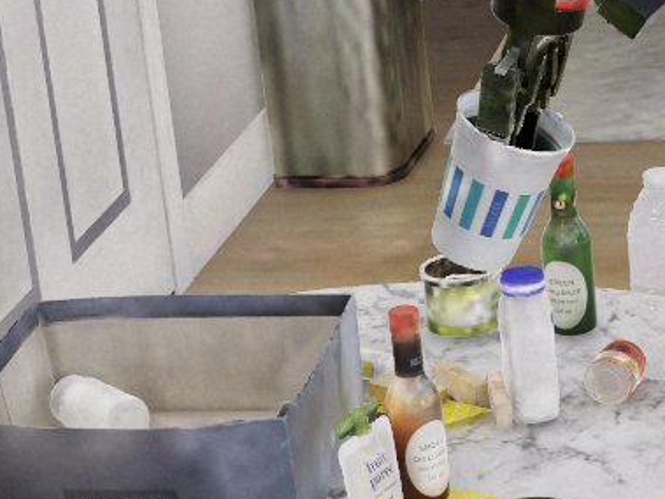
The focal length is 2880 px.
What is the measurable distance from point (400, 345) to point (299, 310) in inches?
9.26

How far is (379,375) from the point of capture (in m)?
2.71

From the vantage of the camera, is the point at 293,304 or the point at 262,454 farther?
the point at 293,304

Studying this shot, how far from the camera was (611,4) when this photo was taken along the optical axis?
2.16 meters

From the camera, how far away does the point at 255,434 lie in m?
2.39

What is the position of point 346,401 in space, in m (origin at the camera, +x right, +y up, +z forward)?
(0.013, -0.136, 2.585)

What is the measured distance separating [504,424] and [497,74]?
0.49 metres

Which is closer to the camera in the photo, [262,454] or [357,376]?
[262,454]

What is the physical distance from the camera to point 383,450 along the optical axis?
7.792 feet

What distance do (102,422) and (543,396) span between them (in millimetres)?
398

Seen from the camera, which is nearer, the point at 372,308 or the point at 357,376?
the point at 357,376

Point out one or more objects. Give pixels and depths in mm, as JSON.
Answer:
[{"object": "clear water bottle", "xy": [657, 280], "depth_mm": 2623}, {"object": "wooden block", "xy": [493, 380], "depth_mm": 2644}, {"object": "striped cup", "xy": [493, 185], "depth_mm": 2276}]

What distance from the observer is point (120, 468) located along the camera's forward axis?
242.1cm

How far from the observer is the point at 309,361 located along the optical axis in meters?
2.66

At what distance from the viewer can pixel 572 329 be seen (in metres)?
2.78

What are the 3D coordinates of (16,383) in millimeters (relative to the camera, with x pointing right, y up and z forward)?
(-289, -123, 2635)

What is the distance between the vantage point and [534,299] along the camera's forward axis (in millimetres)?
2573

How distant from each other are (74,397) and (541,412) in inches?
16.88
